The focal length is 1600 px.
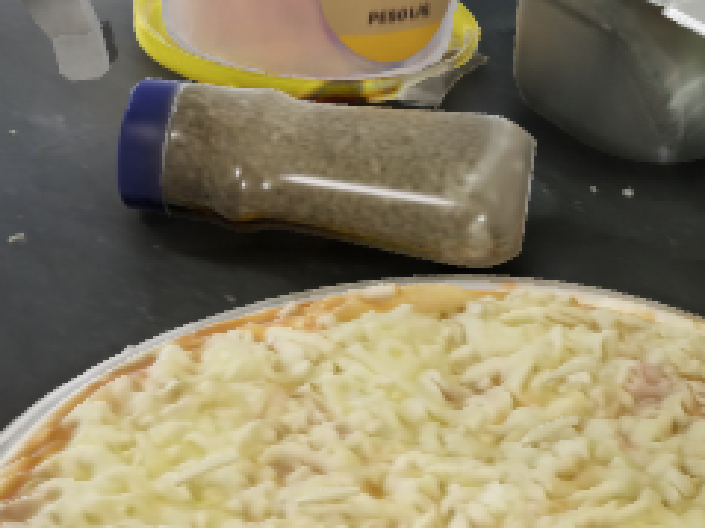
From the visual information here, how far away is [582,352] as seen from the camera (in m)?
0.593

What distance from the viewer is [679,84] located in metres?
0.753

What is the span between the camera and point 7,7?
2.977ft

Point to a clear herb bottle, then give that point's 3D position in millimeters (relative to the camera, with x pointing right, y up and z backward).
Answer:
(334, 184), at (-7, 32, -655)

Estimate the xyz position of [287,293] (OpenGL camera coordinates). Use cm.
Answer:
(-2.5, -1.2, -65.7)

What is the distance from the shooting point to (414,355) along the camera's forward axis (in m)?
0.586

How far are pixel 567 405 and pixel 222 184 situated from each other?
179mm

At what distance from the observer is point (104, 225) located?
69.7 cm

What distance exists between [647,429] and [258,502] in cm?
13.9

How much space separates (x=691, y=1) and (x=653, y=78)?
0.213ft

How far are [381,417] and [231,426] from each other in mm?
51

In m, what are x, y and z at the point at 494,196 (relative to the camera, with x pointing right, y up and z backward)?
(0.057, 0.027, -0.645)

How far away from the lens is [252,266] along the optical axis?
674 millimetres

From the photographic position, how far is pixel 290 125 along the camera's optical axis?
0.673 meters

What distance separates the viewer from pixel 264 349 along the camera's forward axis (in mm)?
581
